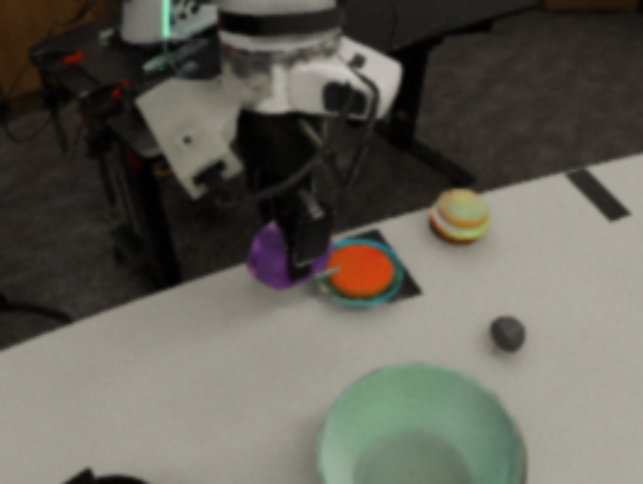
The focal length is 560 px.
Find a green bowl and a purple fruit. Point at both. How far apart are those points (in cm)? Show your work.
Green bowl: pixel (380, 439), depth ≈ 50.0 cm
Purple fruit: pixel (269, 252), depth ≈ 48.9 cm
Offset in the image plane ≈ 19.4 cm
Depth offset = 50.0 - 48.9 = 1.1 cm
Total distance = √(offset in the image plane² + depth offset²) = √(19.4² + 1.1²) = 19.4 cm
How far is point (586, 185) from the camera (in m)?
0.780
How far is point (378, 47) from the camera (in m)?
1.041
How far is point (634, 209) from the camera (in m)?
0.766
